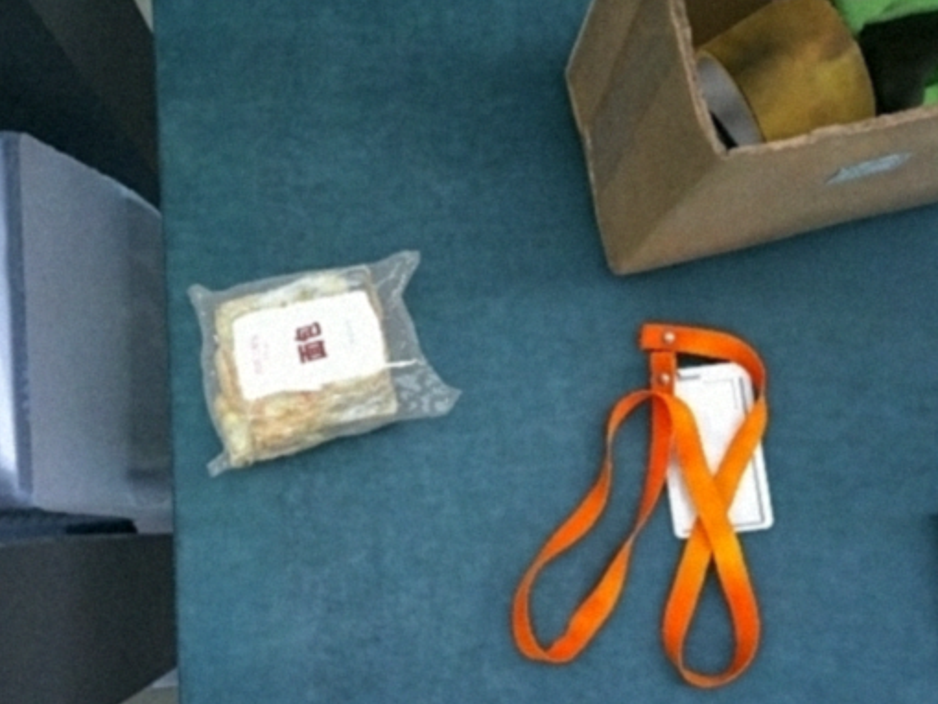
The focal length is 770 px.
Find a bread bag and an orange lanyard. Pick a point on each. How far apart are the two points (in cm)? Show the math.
Bread bag: pixel (371, 362), depth ≈ 40.2 cm
Orange lanyard: pixel (706, 504), depth ≈ 43.9 cm
Gap in the image plane ≈ 20.4 cm
Depth gap = 43.9 − 40.2 = 3.7 cm
Distance = √(gap in the image plane² + depth gap²) = √(20.4² + 3.7²) = 20.7 cm
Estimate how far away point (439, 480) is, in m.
0.455
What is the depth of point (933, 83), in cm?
41.9
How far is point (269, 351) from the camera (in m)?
0.403
